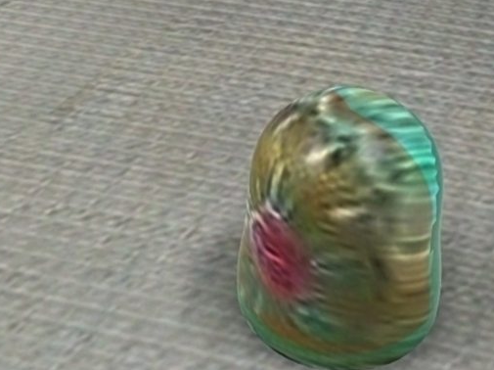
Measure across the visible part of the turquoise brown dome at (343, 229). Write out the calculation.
True span ≈ 5.3 cm
Edges: (244, 226), (440, 232)
Span in the image = sqrt((440 - 244)^2 + (232 - 226)^2) = 196 px
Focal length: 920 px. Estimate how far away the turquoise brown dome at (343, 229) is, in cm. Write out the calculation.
Depth = focal length * true span / span in the image = 920 * 5.3 / 196 = 24.9 cm
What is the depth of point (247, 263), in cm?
26.2
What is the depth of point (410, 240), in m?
0.238
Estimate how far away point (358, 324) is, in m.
0.247
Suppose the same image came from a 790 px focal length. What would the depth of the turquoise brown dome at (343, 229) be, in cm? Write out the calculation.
Depth = focal length * true span / span in the image = 790 * 5.3 / 196 = 21.4 cm
